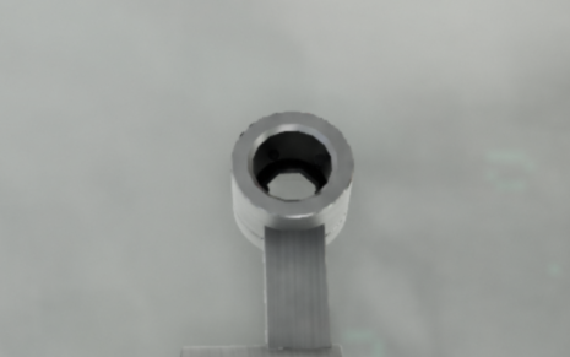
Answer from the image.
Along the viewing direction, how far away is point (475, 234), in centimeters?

24.7 cm

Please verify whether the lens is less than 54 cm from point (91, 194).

Yes

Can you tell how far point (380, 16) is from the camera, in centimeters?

27.2 cm

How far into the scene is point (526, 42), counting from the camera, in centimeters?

27.1 cm

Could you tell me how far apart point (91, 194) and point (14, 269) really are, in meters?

0.027 m

